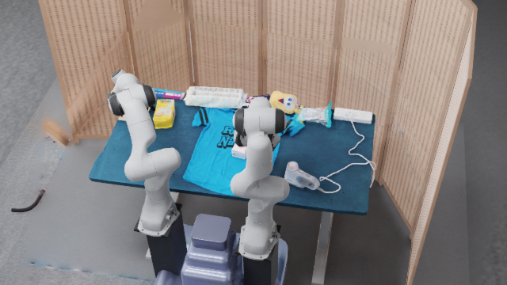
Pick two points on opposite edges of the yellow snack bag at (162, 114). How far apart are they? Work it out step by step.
Real span: about 11.8 cm
Endpoints: (153, 114), (175, 114)
Span in pixels = 175 - 153 = 22 px
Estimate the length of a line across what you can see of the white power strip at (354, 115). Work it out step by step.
Real span: about 20.7 cm
Endpoints: (334, 113), (372, 118)
Span in pixels = sqrt((372 - 334)^2 + (118 - 113)^2) = 38 px
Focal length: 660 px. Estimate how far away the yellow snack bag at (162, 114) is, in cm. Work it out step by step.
Distance = focal length * real span / span in pixels = 660 * 11.8 / 22 = 354.0 cm
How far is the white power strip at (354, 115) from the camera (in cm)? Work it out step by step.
Distance = focal length * real span / span in pixels = 660 * 20.7 / 38 = 359.5 cm
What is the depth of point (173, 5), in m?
4.175
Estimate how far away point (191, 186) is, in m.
3.321
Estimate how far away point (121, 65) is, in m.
4.145
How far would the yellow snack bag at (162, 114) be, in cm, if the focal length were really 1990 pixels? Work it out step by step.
Distance = focal length * real span / span in pixels = 1990 * 11.8 / 22 = 1067.4 cm
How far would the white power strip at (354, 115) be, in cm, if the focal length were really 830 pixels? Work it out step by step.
Distance = focal length * real span / span in pixels = 830 * 20.7 / 38 = 452.1 cm
